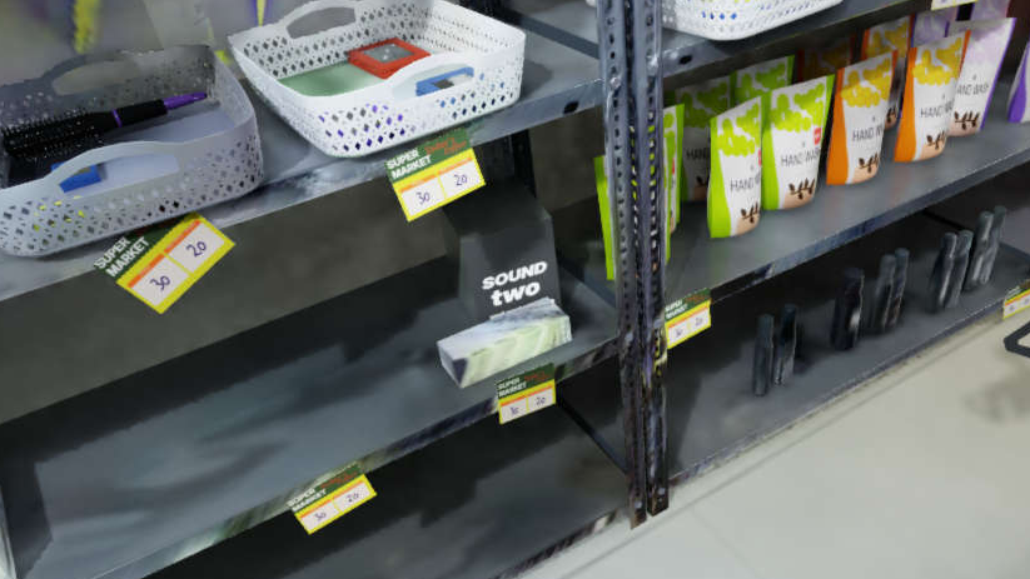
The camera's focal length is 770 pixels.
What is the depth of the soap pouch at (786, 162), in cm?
128.9
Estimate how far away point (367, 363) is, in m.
1.151
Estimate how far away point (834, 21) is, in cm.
105.8
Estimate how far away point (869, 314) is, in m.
1.676
